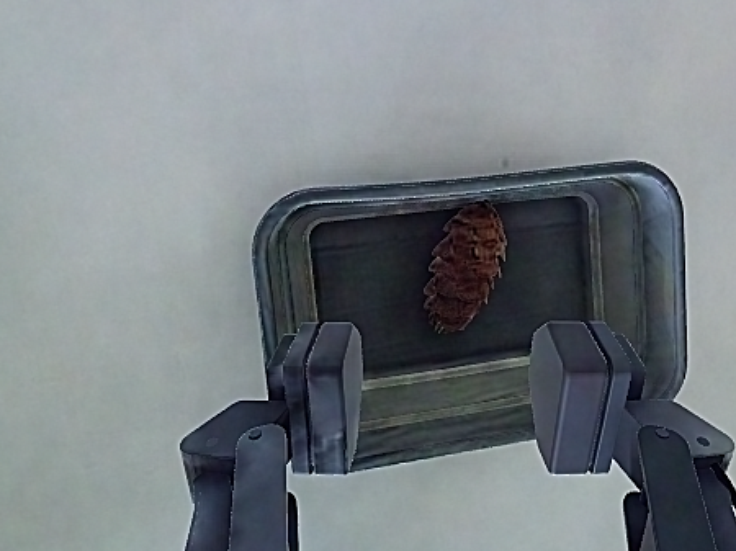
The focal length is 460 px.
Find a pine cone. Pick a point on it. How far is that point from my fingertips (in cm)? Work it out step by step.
Where the fingertips would meet: at (445, 348), depth ≈ 14.4 cm
Pine cone: at (470, 247), depth ≈ 20.5 cm
Forward = object depth - fingertip depth = 20.5 - 14.4 = 6.1 cm
Right of the fingertips ≈ 1.4 cm
Down from the fingertips ≈ -2.7 cm
Distance = √(forward² + right² + down²) = √(6.1² + 1.4² + (-2.7)²) = 6.8 cm
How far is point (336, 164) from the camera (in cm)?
22.7
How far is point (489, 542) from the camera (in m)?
0.254
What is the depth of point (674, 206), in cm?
18.8
